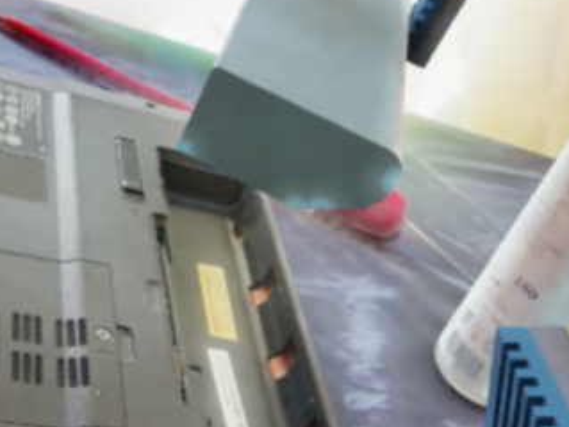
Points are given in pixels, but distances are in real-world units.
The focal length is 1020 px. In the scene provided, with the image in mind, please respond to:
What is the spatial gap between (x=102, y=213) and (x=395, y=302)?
177mm

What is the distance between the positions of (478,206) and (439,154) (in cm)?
5.5

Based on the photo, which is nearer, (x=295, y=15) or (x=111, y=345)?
(x=295, y=15)

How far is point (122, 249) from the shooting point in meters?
0.374

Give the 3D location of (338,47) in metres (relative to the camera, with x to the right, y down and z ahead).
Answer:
(0.013, -0.040, 0.247)

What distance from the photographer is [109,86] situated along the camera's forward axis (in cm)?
56.2

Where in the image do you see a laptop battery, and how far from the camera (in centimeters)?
(323, 90), 22.3 centimeters

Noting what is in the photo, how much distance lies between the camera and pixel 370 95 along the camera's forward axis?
0.761 feet

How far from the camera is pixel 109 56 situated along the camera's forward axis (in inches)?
23.29

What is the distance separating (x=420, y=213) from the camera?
1.946 feet

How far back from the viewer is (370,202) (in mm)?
220

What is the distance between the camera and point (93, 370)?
1.043ft

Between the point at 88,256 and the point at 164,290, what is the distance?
0.030 m

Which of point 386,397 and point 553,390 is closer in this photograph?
point 553,390

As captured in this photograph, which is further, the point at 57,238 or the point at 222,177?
the point at 222,177

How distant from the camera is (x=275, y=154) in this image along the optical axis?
0.713ft

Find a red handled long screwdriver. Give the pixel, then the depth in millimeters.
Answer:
(86, 61), 556 millimeters

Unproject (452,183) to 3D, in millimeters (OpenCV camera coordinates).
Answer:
(105, -19, 644)
